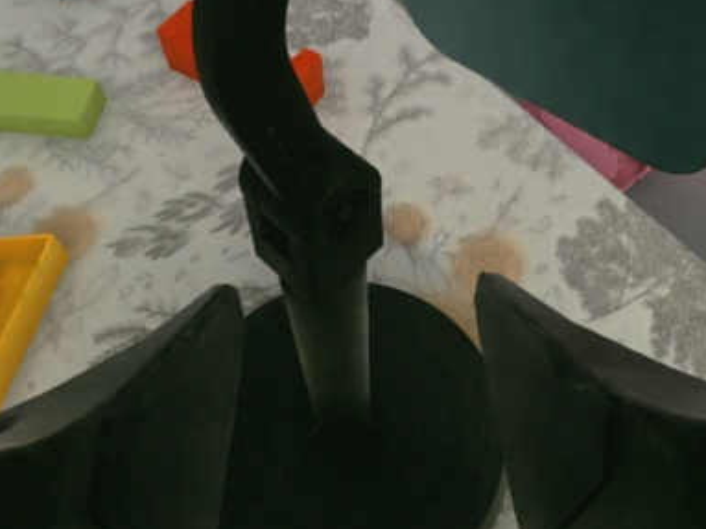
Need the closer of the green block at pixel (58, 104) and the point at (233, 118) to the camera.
The nearer one is the point at (233, 118).
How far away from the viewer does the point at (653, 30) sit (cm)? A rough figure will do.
It's roughly 9 centimetres from the lens.
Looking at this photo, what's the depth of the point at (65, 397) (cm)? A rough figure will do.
Maybe 9 centimetres.
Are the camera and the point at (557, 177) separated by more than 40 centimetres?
nope
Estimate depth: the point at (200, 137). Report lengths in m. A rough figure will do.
0.30 metres, roughly.
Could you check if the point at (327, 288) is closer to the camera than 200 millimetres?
yep
